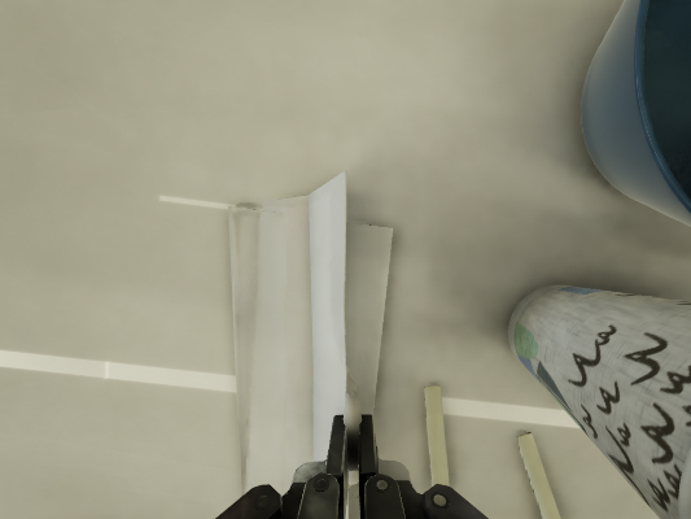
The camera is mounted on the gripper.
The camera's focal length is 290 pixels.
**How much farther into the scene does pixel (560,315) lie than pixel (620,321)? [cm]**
2.9 cm, approximately.

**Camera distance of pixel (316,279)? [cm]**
17.1 cm, roughly.

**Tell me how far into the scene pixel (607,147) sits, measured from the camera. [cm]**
13.9 cm or so.

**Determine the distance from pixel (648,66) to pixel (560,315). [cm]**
My estimate is 15.3 cm.

